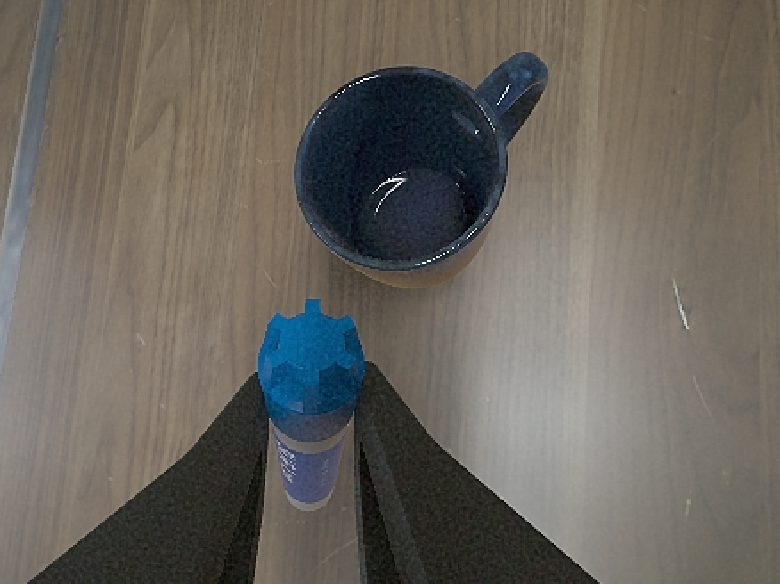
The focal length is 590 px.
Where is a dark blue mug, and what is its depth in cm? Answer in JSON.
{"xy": [392, 164], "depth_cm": 32.3}
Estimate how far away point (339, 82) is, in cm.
36.0
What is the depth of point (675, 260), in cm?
30.2
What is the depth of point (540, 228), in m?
0.319
